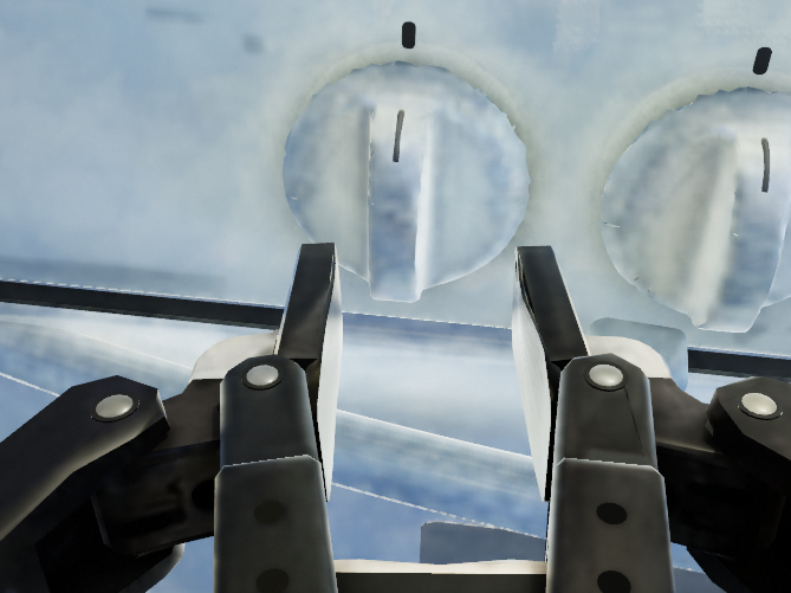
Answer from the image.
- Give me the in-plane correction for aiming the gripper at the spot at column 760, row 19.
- Right by 2.7 inches, then up by 1.6 inches.
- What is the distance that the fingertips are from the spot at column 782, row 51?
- 3.6 inches.
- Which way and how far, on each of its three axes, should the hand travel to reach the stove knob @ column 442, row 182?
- Right by 0.2 inches, then up by 0.2 inches, then forward by 1.5 inches.
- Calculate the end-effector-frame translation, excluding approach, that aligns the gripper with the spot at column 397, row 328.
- Left by 0.3 inches, then down by 2.5 inches.
